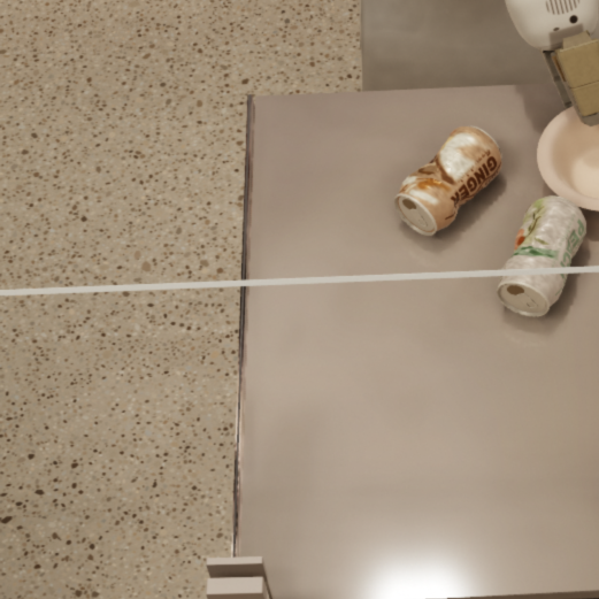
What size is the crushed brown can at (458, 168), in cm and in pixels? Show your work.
Real span ≈ 12.3 cm
Endpoints: (407, 222), (491, 136)
Span in the image = √((491 − 407)² + (222 − 136)²) = 120 px
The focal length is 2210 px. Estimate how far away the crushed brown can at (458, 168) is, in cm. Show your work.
Distance from the camera = focal length × real span ÷ span in the image = 2210 × 12.3 ÷ 120 = 226.5 cm
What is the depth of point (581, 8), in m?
2.230
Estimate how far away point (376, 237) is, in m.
2.272
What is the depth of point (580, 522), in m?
2.072
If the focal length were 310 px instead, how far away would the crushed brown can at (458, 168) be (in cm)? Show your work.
Distance from the camera = focal length × real span ÷ span in the image = 310 × 12.3 ÷ 120 = 31.8 cm
